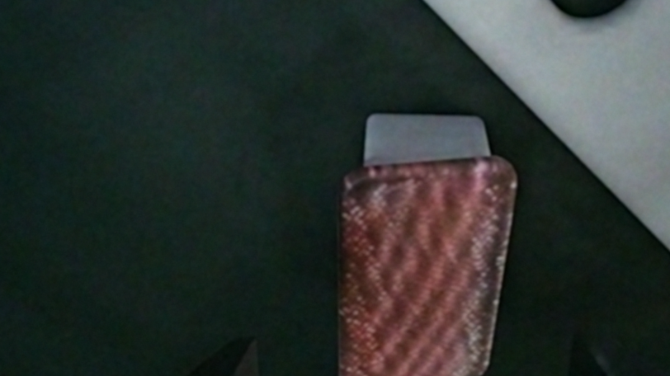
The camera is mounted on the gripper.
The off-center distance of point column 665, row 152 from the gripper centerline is 6.7 centimetres to the right.
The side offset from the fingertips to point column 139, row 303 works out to 8.6 centimetres to the left.
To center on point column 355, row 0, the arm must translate left.
